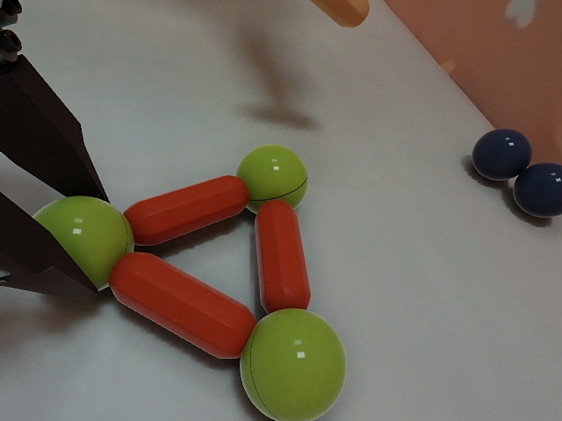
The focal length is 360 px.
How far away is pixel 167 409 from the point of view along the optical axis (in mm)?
117

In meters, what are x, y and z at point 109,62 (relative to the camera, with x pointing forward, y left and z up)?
(0.233, 0.111, 0.096)

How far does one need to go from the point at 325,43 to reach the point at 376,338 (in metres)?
0.28

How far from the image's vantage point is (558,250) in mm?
218

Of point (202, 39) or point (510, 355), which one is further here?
point (202, 39)

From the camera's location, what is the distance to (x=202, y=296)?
0.12m

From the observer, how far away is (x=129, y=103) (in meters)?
0.21

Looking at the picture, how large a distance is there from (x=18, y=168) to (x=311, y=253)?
139mm

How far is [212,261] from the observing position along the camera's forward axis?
0.16 m

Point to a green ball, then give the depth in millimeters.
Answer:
(300, 346), 105 millimeters

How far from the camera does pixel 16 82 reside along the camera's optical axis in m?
0.10

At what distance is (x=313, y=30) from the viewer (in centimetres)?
34.8

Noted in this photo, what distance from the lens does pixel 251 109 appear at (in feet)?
0.78

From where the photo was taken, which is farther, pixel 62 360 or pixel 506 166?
pixel 506 166

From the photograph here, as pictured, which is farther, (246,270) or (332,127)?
(332,127)

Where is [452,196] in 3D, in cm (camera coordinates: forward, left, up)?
(22.7, -10.8, 0.9)

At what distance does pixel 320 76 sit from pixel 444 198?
139mm

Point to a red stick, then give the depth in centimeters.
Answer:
(165, 214), 13.5 centimeters

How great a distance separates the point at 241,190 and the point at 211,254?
3.1 centimetres

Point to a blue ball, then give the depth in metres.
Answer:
[494, 147], 0.229 metres
